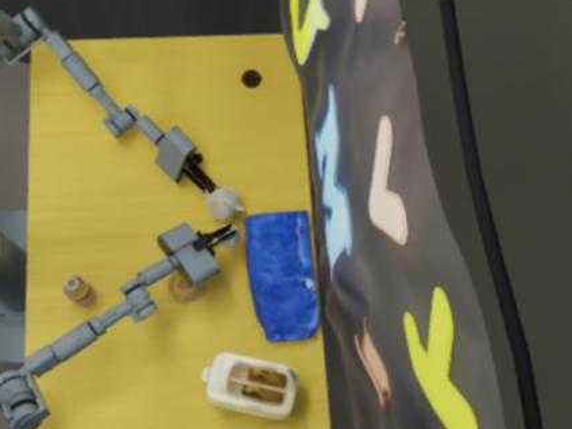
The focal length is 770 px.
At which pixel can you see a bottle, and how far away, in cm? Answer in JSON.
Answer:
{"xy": [77, 283], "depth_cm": 192.9}

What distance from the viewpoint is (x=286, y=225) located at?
2.16 m

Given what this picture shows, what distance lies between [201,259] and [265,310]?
27.3cm

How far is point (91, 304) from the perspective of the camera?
2077 mm

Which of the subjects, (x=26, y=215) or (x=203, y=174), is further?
(x=26, y=215)

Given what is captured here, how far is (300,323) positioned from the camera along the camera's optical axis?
207.2cm

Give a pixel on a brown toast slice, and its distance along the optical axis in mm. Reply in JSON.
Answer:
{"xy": [271, 398], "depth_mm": 1850}

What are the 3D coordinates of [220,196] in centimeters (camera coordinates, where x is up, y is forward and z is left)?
(4.9, 206.3, 17.6)

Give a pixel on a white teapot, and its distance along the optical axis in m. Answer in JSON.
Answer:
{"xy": [230, 198], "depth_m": 2.071}

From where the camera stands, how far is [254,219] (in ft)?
7.12

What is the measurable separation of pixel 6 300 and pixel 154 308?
0.73 m

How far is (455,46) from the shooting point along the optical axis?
104.0 cm

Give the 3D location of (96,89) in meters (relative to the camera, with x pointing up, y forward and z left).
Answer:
(0.337, 2.084, 0.512)

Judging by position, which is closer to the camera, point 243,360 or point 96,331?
point 96,331

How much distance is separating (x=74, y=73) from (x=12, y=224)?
741mm

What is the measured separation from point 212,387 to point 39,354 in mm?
419

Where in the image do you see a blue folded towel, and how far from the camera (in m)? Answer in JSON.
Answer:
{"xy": [267, 247], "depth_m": 2.151}

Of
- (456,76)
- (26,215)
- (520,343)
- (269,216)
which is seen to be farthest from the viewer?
(26,215)

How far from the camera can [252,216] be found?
2177 millimetres

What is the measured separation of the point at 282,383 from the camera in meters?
1.87

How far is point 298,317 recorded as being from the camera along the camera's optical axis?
2076mm
